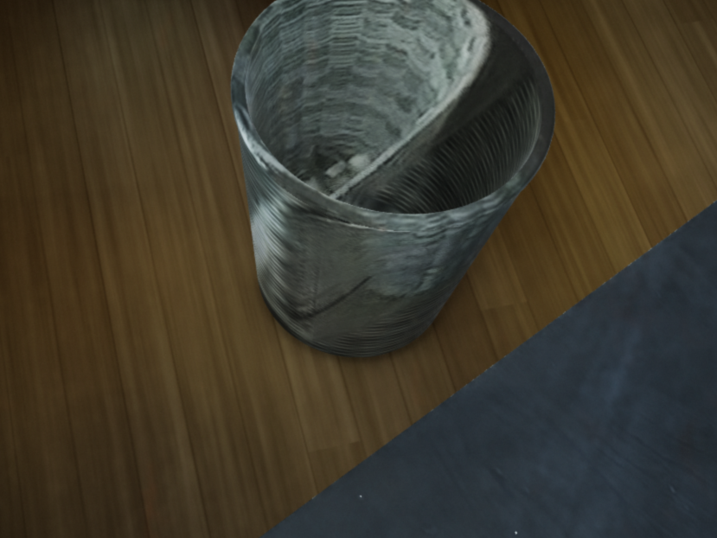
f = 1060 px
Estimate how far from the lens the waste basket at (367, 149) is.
1.16 meters
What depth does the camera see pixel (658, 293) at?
0.69 meters
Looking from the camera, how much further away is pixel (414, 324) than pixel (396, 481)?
0.48 meters
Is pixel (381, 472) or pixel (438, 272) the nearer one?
pixel (381, 472)
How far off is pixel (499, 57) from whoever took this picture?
0.98 meters
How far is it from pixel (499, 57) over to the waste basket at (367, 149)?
0.23 meters
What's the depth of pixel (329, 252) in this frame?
0.91 meters
